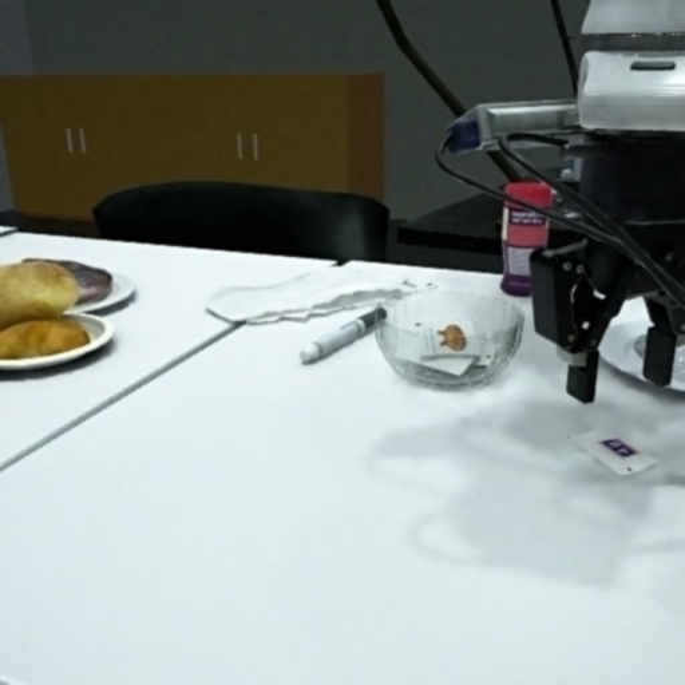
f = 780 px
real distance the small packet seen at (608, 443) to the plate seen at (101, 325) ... 0.482 m
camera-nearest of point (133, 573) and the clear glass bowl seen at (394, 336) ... Point (133, 573)
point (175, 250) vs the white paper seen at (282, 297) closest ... The white paper seen at (282, 297)
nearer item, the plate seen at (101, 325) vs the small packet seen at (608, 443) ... The small packet
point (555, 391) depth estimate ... 0.636 m
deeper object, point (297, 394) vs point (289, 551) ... Point (297, 394)
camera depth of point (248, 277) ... 0.972 m
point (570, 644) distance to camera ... 0.364 m
